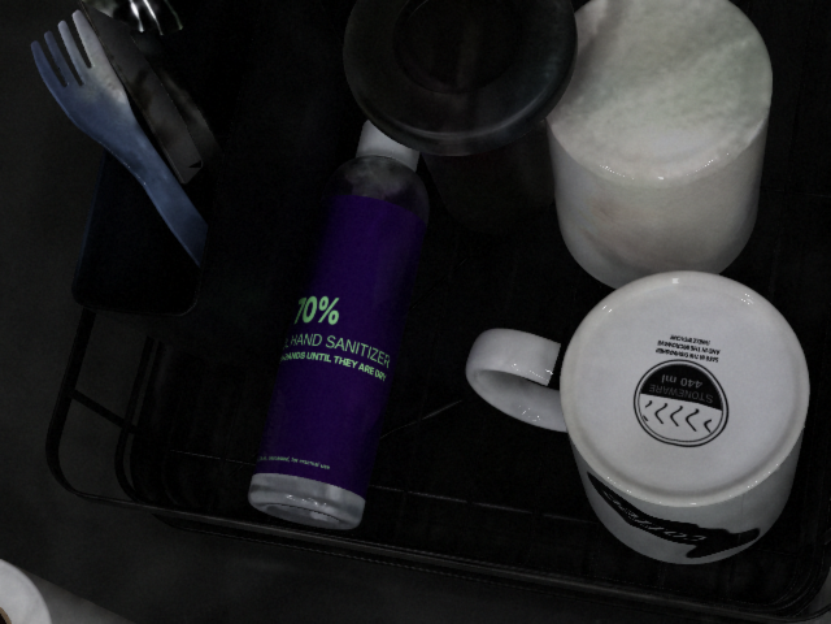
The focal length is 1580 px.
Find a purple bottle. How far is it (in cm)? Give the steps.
Position in the image: (355, 351)
Opposite edges: (301, 523), (385, 158)
Apparent size = sqrt((385 - 301)**2 + (523 - 158)**2) = 375 px
True size ~ 15.6 cm
Distance from the camera = focal length * true size / apparent size = 1580 * 15.6 / 375 = 65.7 cm
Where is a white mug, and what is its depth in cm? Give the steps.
Position in the image: (712, 410)
Opposite edges: (580, 474), (763, 297)
Apparent size = sqrt((763 - 580)**2 + (474 - 297)**2) = 255 px
True size ~ 8.9 cm
Distance from the camera = focal length * true size / apparent size = 1580 * 8.9 / 255 = 55.1 cm
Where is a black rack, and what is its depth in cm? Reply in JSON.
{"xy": [164, 508], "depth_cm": 59.0}
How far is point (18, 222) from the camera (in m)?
0.79
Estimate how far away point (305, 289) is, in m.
0.65
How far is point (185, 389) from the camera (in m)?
0.69
